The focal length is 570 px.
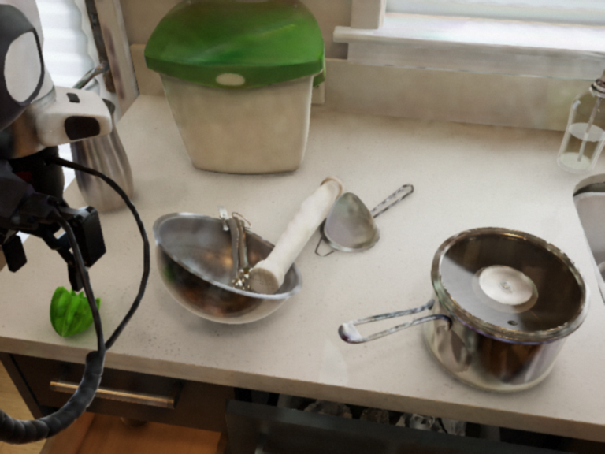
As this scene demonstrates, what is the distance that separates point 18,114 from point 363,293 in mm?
492

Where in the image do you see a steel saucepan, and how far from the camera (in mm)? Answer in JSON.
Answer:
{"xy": [447, 344], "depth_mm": 655}

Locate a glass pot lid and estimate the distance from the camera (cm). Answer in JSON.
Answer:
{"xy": [530, 285], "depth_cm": 65.4}

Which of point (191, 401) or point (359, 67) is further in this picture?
point (359, 67)

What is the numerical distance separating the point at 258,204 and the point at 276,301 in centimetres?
28.3

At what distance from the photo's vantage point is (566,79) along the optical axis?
3.359ft

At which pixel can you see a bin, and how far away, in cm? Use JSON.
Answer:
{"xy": [254, 65], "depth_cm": 81.6}

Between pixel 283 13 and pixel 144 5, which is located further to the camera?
pixel 144 5

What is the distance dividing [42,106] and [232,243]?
338 mm

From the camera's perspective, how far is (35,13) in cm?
47.6

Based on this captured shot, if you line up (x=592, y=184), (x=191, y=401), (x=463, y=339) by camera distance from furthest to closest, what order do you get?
(x=592, y=184)
(x=191, y=401)
(x=463, y=339)

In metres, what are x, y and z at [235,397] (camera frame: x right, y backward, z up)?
(-0.089, -0.769, -0.229)

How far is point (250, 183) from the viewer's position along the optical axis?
3.170 feet

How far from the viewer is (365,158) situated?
3.346 ft

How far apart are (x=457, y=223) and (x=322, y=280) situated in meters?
0.244

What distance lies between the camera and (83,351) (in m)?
0.716

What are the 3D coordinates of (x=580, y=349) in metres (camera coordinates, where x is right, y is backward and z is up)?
(0.345, -0.710, -0.152)

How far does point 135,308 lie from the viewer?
46.3cm

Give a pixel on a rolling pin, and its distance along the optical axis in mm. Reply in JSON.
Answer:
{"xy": [271, 268], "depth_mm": 690}

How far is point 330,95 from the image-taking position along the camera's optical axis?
1.123m

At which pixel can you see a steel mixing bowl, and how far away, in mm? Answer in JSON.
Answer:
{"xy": [196, 266], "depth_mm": 782}

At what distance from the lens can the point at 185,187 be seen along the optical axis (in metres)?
0.958
